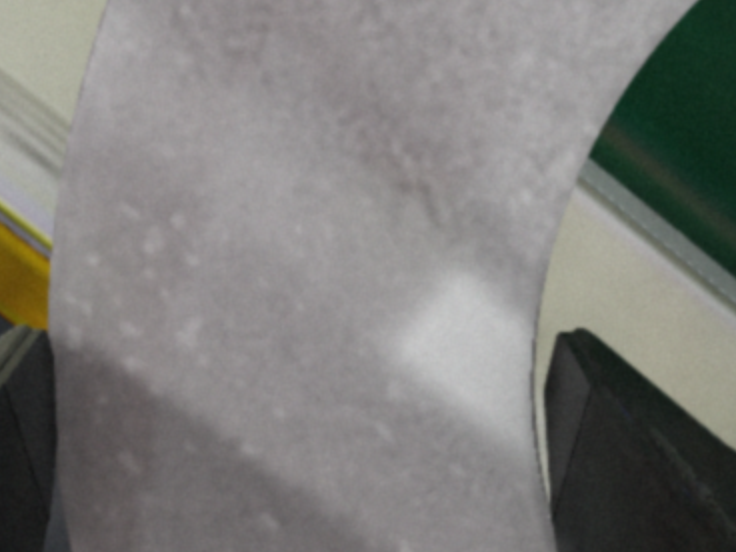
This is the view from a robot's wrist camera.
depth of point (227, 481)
Roughly 15.2 centimeters from the viewpoint.

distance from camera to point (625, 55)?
I'd say 14.5 centimeters.

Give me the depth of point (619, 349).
Depth: 23.7 centimeters.

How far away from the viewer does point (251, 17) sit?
Somewhere near 14.4 centimeters.

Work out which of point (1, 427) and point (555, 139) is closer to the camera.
Point (1, 427) sits closer.

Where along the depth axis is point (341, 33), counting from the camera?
About 14.4 centimeters from the camera.

